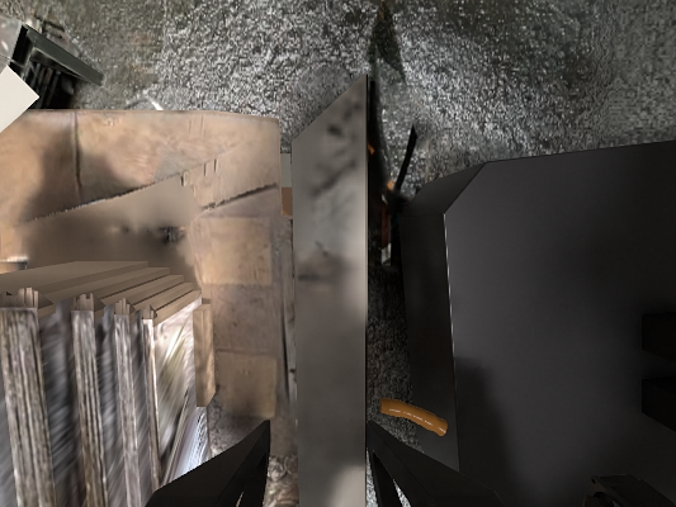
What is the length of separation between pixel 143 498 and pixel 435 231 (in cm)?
41.5

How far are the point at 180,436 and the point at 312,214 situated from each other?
0.369ft

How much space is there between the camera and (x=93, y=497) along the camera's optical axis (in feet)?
0.289

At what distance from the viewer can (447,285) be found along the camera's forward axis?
0.423 m

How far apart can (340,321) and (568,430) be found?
0.506 m

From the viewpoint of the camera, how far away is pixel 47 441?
0.075 m

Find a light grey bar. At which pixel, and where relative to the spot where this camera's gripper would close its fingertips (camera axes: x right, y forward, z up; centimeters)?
(316, 155), offset (0.0, -1.4, 13.5)

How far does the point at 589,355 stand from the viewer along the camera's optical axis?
1.476 feet

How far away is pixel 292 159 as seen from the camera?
0.134 meters

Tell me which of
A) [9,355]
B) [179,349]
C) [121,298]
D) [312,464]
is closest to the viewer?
[9,355]

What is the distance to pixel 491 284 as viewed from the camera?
0.426 m

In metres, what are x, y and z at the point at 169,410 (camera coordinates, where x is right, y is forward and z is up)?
(-0.067, 0.111, -0.062)

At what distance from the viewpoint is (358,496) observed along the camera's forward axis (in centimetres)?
15.4

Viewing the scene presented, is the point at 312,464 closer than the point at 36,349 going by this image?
No

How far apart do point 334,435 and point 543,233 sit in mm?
406

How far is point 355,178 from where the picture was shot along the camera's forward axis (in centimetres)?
13.8

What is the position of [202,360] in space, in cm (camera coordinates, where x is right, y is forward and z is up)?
(-6.6, 13.6, -5.1)

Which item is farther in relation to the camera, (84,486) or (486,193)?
(486,193)
